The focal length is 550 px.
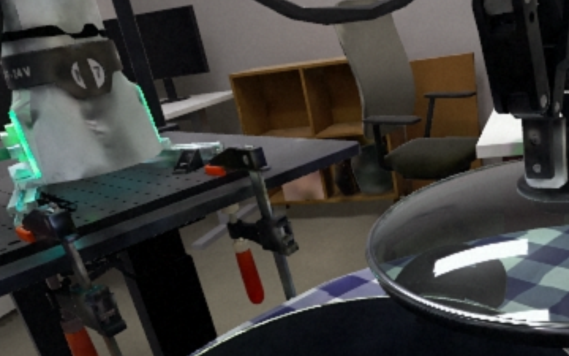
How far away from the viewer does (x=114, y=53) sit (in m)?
0.72

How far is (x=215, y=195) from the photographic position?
0.65m

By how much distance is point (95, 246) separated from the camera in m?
0.57

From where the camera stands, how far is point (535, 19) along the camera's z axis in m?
0.23

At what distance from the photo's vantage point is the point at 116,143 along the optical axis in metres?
0.70

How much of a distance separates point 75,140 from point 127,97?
0.276ft

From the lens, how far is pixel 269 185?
678 millimetres

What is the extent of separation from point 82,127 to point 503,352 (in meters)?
0.54

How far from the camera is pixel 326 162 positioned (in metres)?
0.73

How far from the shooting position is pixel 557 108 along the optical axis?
25.3cm

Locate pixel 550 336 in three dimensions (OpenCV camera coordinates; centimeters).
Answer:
(10.8, 6.4, 20.2)

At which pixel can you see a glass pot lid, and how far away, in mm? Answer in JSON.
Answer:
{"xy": [430, 255], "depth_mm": 274}

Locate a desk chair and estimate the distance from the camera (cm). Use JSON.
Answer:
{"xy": [438, 162], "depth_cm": 219.9}

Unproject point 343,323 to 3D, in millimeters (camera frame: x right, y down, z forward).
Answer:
(41, 99, 364)
